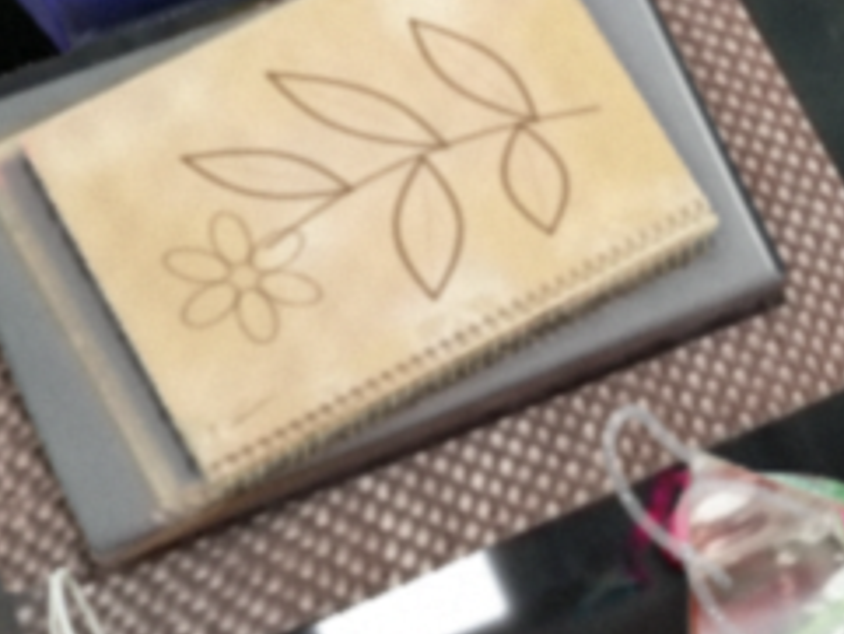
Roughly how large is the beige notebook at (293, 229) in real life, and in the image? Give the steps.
Physical size ≈ 27.6 cm
Endpoints: (116, 320), (619, 64)
Size in the image = √((619 - 116)² + (320 - 64)²) = 564 px
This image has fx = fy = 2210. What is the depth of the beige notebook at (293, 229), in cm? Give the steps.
Distance from the camera = focal length × physical size / size in the image = 2210 × 27.6 / 564 = 108.1 cm
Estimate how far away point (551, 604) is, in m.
1.04
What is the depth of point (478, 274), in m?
1.05
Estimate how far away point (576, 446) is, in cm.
106.7
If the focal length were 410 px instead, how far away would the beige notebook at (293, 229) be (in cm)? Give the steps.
Distance from the camera = focal length × physical size / size in the image = 410 × 27.6 / 564 = 20.1 cm
